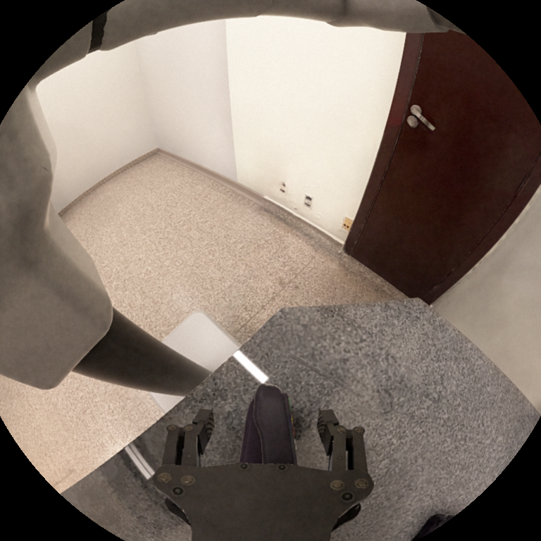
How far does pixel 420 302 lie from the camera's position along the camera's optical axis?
8.97 inches

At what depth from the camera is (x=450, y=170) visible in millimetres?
627

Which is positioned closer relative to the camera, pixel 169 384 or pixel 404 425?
pixel 404 425

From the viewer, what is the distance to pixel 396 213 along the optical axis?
0.990m

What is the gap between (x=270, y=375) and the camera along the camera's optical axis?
18.8 centimetres

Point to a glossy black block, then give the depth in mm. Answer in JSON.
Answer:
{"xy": [262, 426], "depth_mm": 105}

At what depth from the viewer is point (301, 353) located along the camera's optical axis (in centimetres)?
20.0

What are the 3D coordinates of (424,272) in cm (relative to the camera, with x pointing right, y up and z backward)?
(94.7, -1.1, -106.4)

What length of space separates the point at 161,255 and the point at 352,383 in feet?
5.184

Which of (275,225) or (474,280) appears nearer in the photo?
(474,280)

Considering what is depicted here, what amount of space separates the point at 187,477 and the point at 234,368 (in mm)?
141

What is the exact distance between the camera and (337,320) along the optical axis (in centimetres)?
22.0

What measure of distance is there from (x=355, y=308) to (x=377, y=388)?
0.095 m

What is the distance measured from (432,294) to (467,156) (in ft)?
2.928

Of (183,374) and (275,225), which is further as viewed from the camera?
(275,225)

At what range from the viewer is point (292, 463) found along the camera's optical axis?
91mm

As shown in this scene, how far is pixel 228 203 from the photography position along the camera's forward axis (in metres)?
1.803

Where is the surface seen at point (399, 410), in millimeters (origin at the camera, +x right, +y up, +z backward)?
(134, -145, -157)
